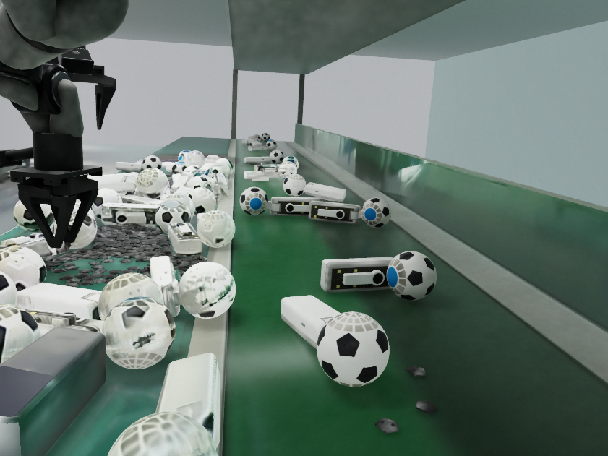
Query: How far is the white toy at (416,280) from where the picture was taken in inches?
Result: About 24.1 in.
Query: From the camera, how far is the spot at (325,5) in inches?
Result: About 48.0 in.
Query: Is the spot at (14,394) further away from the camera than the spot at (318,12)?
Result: No.
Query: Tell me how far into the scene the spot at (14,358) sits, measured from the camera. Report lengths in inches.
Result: About 14.0 in.
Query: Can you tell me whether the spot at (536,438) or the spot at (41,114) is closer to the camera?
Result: The spot at (536,438).
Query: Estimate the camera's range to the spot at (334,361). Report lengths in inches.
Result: About 16.1 in.
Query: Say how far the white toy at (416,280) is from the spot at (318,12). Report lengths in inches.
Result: About 38.0 in.
